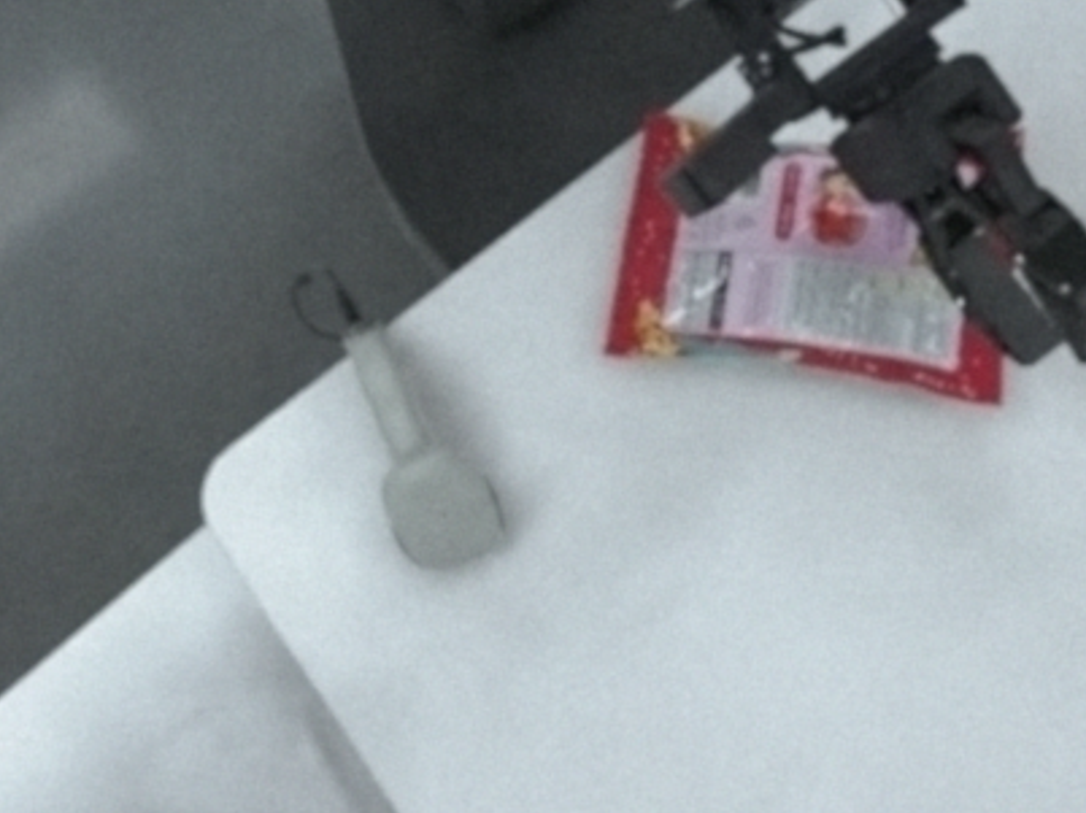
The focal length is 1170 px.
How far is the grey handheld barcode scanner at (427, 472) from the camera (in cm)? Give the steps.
Actual span ≈ 17.0 cm
Endpoints: (366, 318), (464, 563)
Span in the image = √((464 - 366)² + (563 - 318)²) = 264 px
Depth = focal length · actual span / span in the image = 1170 · 17.0 / 264 = 75.3 cm
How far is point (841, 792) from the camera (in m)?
0.677
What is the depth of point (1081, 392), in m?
0.718
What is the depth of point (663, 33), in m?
1.370
